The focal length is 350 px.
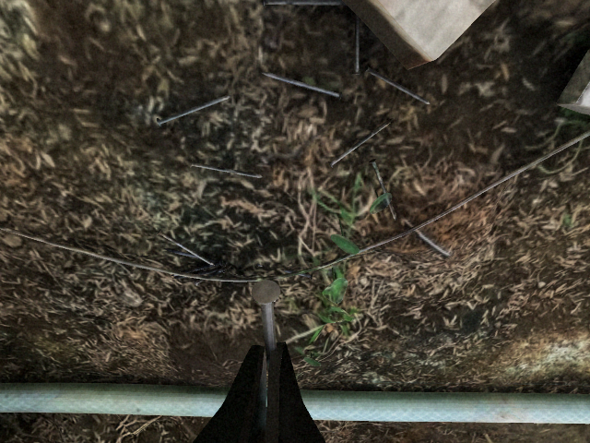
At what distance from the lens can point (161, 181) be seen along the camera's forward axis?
0.204 meters

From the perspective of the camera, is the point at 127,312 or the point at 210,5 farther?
the point at 127,312

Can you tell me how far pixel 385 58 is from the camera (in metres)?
0.172

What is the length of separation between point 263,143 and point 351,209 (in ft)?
0.215

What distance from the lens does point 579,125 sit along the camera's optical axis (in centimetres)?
18.9

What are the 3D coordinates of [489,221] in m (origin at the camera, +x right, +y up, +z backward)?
(0.122, 0.000, -0.221)

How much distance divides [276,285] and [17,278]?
0.242m

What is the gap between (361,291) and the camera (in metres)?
0.254

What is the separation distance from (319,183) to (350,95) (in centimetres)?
5.1

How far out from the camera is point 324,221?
21.9 centimetres

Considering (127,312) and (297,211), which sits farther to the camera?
(127,312)

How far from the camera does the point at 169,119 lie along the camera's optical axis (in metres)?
0.182

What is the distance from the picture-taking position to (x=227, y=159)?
199mm

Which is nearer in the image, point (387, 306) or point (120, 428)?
point (387, 306)

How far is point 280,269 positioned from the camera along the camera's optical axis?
0.241 m

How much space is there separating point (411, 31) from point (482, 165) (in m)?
0.109

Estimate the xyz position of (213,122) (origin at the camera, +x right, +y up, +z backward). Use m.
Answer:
(-0.043, 0.052, -0.187)
